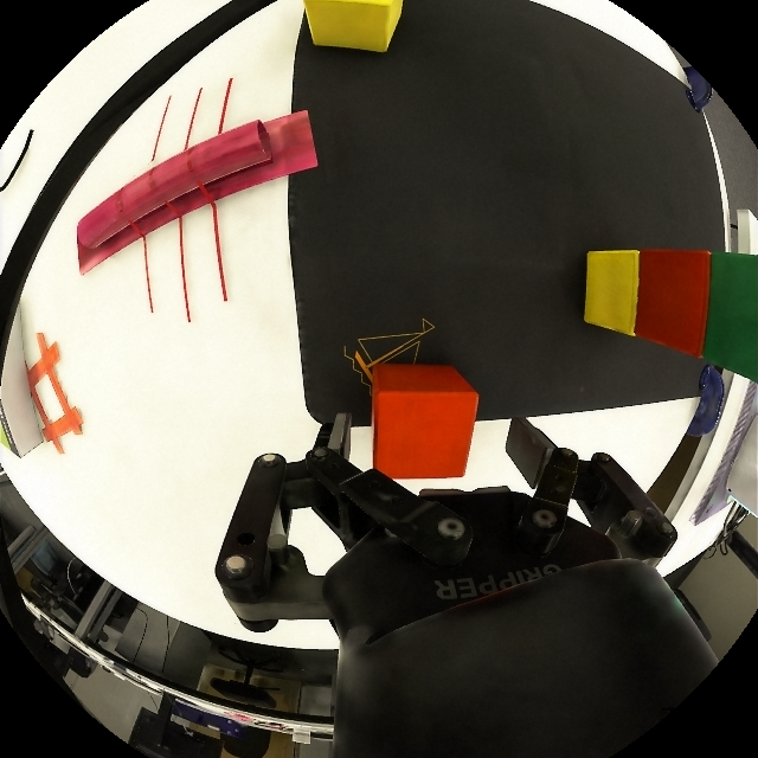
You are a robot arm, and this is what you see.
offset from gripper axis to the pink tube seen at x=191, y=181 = 136 millimetres to the left, 142 millimetres up
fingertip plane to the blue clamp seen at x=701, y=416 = 31 millimetres
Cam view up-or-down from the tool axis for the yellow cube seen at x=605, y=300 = Up
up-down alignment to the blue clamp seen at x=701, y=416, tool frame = 32 millimetres down
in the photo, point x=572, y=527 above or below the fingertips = Below
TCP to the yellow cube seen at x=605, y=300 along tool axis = 6 millimetres
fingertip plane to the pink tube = 5 millimetres
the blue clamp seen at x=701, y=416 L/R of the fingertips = Right
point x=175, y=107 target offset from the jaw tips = 174 millimetres to the left, 222 millimetres up, 25 millimetres forward
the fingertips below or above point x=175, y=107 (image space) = Below
